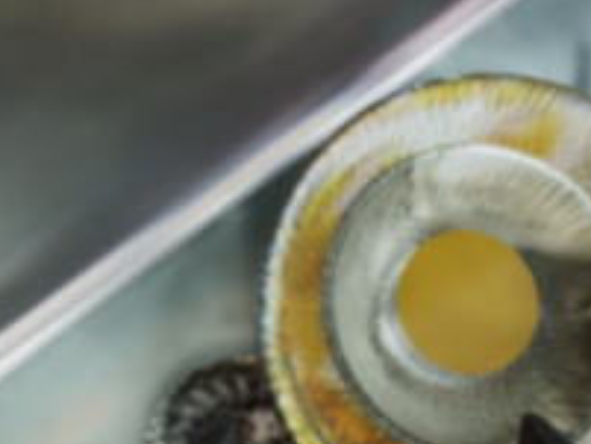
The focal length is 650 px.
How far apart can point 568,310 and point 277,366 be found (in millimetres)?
121

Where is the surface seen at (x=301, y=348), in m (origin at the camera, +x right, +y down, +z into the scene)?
(0.003, 0.047, 0.245)

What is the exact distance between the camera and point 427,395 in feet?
0.829

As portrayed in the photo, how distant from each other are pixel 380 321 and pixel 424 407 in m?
0.038

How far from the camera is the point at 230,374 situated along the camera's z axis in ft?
0.818

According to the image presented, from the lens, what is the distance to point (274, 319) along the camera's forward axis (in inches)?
8.81

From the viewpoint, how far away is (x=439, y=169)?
24.2cm

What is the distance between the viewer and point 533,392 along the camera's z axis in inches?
9.61

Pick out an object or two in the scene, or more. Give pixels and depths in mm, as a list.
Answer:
- small bowl (539, 310): 261 mm

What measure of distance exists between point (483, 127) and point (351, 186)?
6.0 centimetres

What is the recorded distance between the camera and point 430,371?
25.9cm

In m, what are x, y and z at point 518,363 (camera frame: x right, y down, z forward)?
(0.092, 0.058, 0.257)

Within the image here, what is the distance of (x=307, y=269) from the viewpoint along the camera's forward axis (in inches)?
10.04

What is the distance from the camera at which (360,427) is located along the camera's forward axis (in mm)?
247
